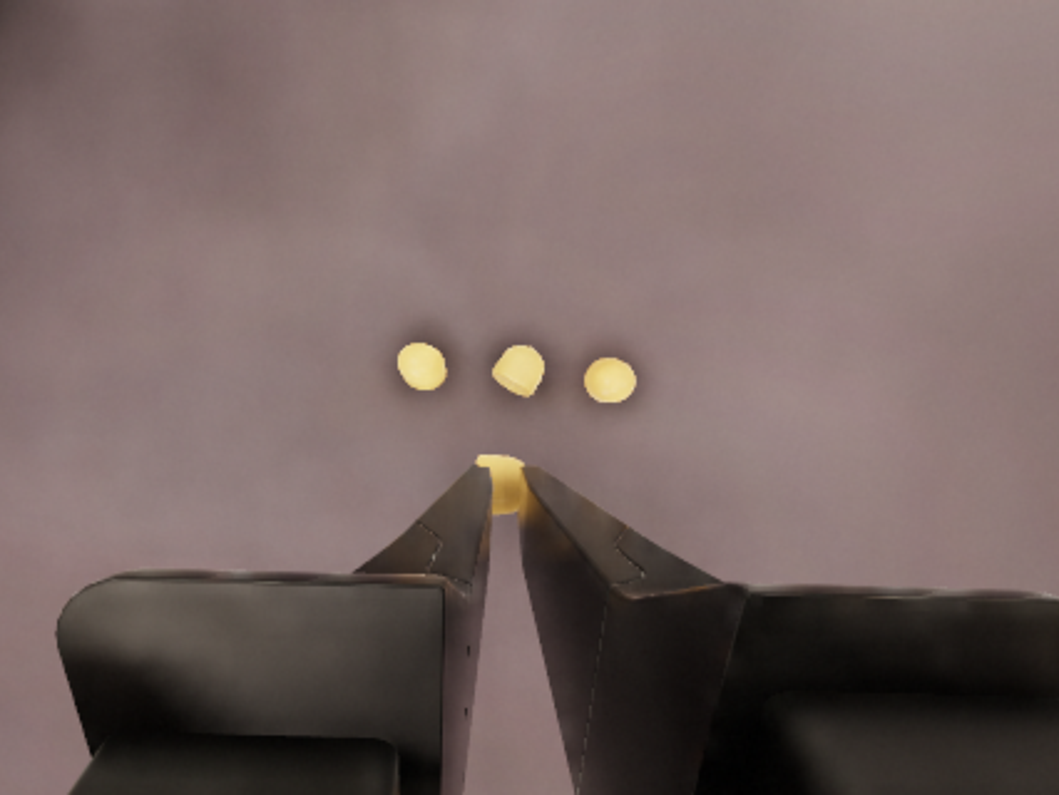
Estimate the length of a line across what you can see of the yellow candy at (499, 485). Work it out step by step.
Real span ≈ 1.2 cm
Edges: (499, 455), (499, 514)
Span in the image = 514 - 455 = 59 px
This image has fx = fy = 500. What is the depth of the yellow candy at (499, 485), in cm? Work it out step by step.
Depth = focal length · real span / span in the image = 500 · 1.2 / 59 = 10.2 cm
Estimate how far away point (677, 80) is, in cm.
14.4
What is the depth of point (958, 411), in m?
0.15
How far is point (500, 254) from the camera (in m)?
0.15
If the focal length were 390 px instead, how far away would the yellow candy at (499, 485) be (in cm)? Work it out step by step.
Depth = focal length · real span / span in the image = 390 · 1.2 / 59 = 7.9 cm
